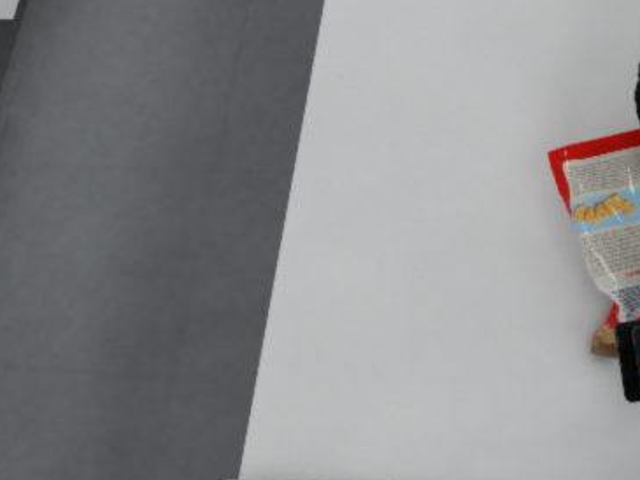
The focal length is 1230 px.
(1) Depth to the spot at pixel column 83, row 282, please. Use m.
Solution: around 2.13 meters
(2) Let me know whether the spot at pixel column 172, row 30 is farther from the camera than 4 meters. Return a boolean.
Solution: false
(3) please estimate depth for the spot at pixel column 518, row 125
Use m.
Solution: around 1.24 meters
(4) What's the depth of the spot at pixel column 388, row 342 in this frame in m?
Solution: around 1.16 meters
